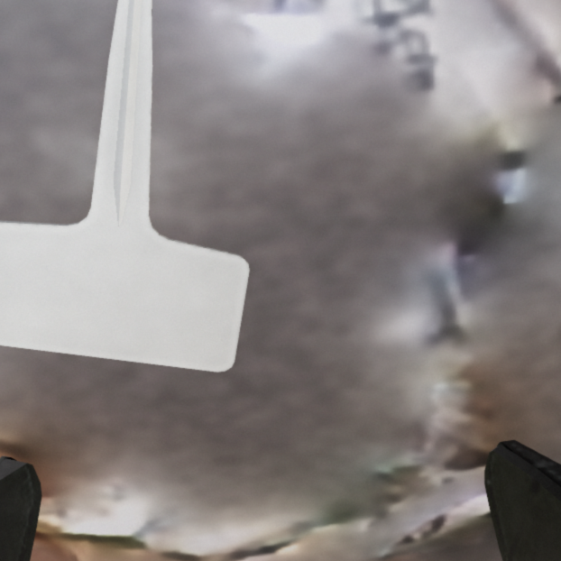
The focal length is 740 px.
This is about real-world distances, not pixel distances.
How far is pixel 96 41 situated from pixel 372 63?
5.8 cm

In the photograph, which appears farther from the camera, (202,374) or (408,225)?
(202,374)

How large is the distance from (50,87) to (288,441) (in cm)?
11.0

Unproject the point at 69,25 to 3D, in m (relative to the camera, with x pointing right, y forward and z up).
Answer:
(-0.043, 0.150, 0.052)

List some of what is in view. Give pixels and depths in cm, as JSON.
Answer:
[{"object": "tag", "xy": [96, 267], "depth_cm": 17.6}]

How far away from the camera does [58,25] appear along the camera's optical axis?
150 mm

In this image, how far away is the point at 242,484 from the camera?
0.211 metres

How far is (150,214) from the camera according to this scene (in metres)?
0.171

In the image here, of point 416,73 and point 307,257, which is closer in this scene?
point 416,73

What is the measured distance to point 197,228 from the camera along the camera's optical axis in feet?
0.566

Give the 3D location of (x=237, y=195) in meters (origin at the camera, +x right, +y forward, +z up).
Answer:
(-0.010, 0.169, 0.019)

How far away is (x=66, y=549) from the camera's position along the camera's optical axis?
22.3 centimetres

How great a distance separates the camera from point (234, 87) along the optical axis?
0.157m

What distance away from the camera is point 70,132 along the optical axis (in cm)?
16.1

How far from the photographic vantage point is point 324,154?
0.164m

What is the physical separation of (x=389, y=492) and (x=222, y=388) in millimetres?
59

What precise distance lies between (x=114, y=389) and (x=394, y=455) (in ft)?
0.257

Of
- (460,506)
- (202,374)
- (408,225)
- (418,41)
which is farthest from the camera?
(460,506)
